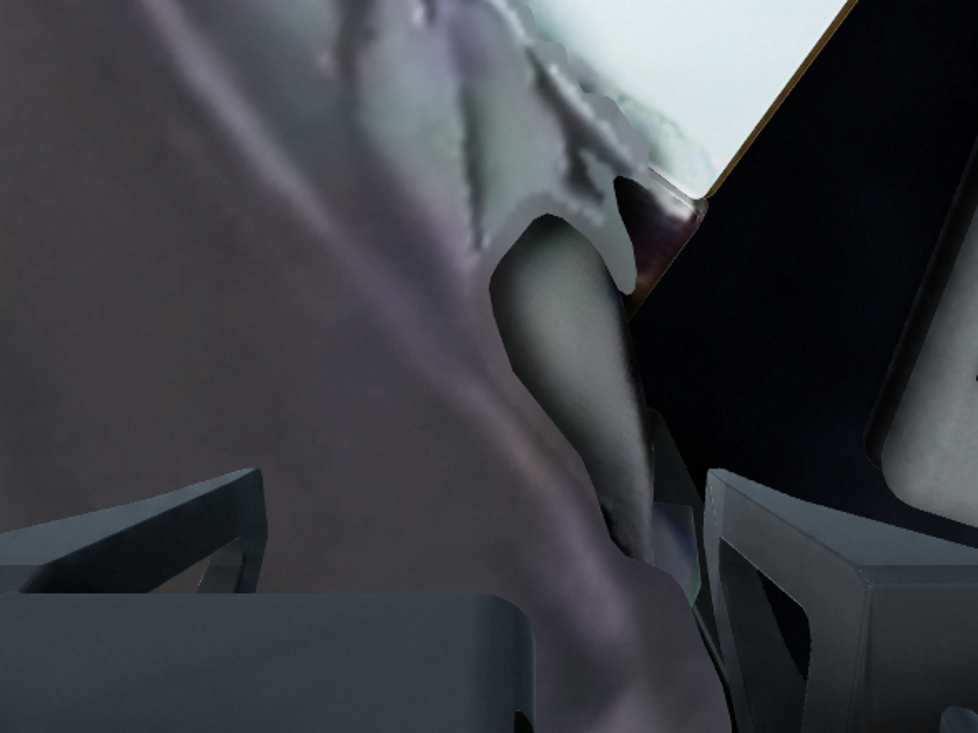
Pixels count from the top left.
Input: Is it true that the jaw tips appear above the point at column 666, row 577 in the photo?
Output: yes
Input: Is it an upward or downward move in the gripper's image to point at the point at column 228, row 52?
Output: up
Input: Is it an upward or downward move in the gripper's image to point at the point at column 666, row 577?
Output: down
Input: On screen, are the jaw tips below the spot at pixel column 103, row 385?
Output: yes
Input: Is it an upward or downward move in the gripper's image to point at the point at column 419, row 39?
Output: up
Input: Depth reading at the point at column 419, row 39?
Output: about 28.8 cm
